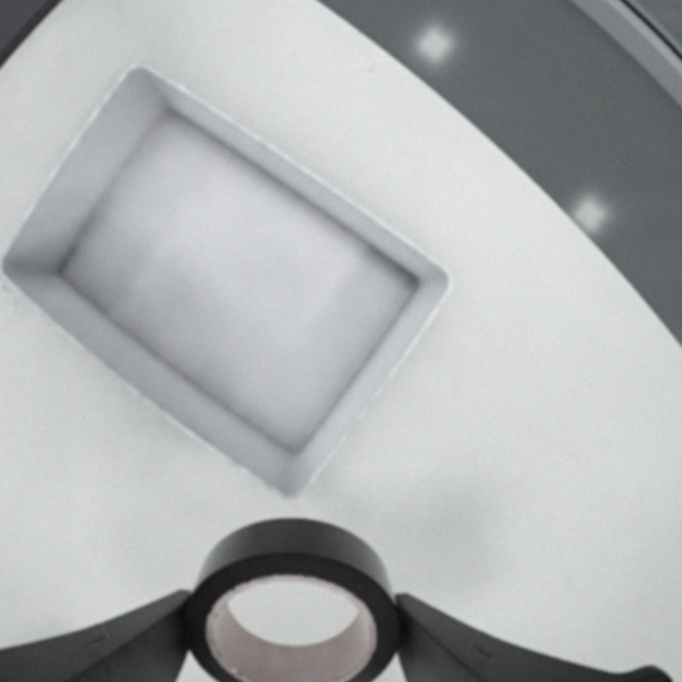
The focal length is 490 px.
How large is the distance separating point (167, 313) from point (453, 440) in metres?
0.151

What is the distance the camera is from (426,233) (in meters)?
0.226

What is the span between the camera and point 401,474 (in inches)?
9.38

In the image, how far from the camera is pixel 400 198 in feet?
0.735

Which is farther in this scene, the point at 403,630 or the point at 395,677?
the point at 395,677

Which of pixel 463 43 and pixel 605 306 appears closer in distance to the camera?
pixel 605 306

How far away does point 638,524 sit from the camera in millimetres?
252

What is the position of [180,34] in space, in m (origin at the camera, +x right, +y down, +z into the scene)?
(-0.083, -0.157, 0.209)

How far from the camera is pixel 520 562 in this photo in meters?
0.249

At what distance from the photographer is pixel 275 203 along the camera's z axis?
0.716 ft

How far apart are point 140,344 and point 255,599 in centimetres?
15.0

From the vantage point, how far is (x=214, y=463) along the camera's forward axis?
233 mm

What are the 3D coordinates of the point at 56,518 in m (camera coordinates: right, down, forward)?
(-0.155, 0.106, 0.233)

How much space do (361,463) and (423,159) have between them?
15.0 cm

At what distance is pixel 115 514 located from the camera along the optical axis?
234mm

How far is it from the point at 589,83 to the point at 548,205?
1012 millimetres

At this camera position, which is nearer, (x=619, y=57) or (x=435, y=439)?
(x=435, y=439)
